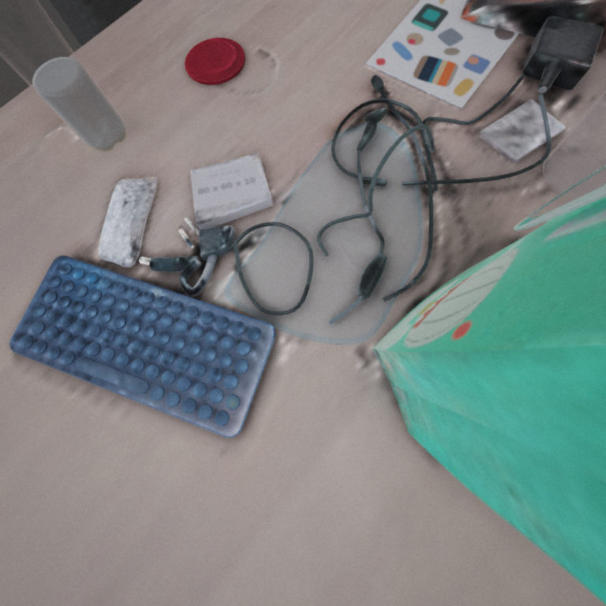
Along the camera's viewing axis, the pale grey packet at pixel (124, 226) is 353 mm out.
Relative to the camera, the small black charger at pixel (560, 40) sits at a depth of 369 mm.
In camera coordinates, the point at (599, 483) has a depth of 106 mm.
Between the blue keyboard at pixel (222, 370) and the colourful sticker sheet at pixel (439, 46), the distance is 516 mm.
Taking depth into account, the red round coaster at pixel (222, 53) and the pale grey packet at pixel (124, 226) are 297 mm apart.
The camera is separated from the point at (513, 282) by 150 mm.
